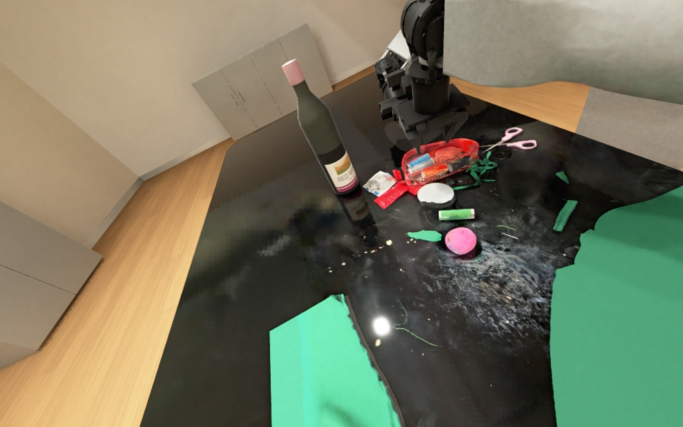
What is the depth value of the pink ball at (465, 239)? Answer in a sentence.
Looking through the camera, the pink ball at (465, 239) is about 351 mm away.
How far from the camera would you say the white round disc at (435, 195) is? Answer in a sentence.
Measured from the camera, the white round disc at (435, 195) is 465 mm away.
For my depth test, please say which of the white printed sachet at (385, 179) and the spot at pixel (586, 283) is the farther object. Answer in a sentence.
Of the pair the white printed sachet at (385, 179) and the spot at pixel (586, 283), the one farther out is the white printed sachet at (385, 179).
